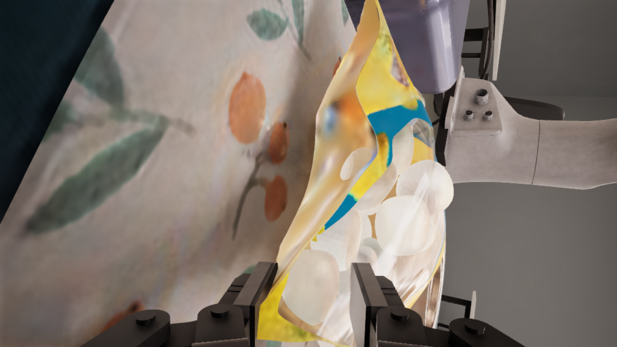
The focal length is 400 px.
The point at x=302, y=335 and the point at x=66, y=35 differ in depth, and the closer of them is the point at x=66, y=35.
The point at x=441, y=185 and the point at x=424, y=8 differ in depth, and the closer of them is the point at x=441, y=185.
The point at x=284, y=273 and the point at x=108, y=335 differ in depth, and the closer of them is the point at x=108, y=335.
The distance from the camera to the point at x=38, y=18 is 9.2 centimetres.
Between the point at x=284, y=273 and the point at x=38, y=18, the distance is 9.9 centimetres.
